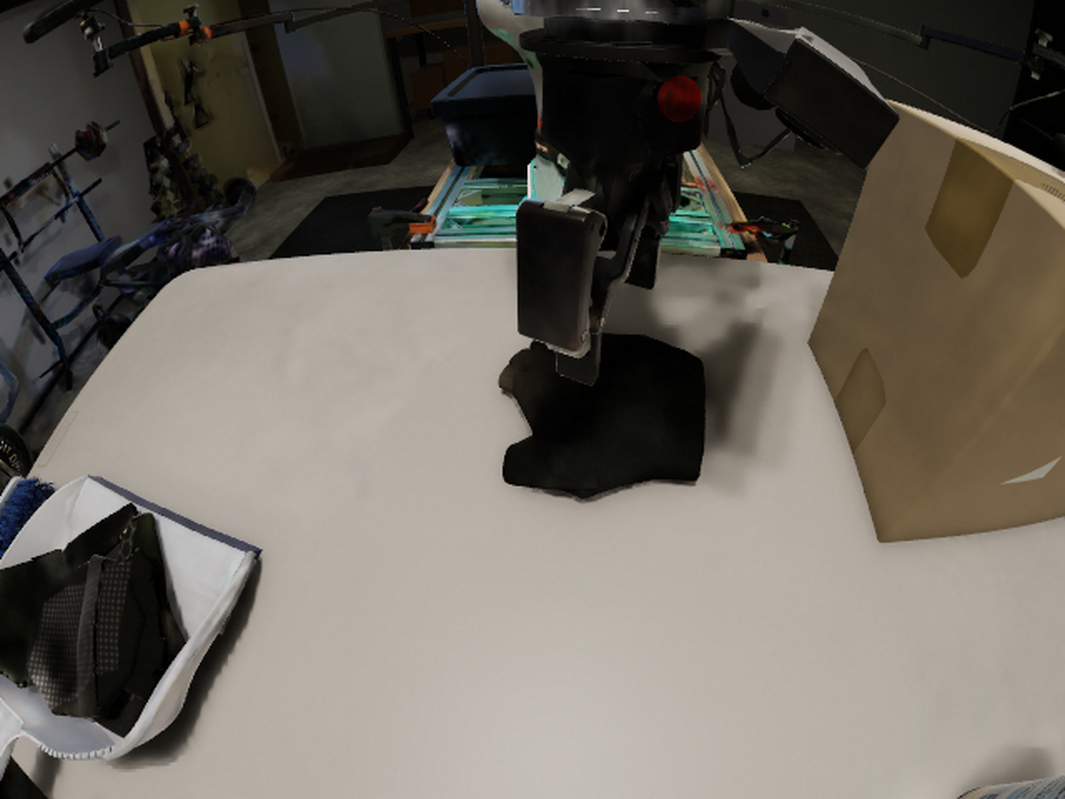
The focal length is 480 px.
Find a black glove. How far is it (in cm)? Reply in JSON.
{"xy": [593, 443], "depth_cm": 28.1}
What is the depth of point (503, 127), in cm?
80.2
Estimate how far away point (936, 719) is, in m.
0.158
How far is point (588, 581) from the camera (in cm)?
24.7
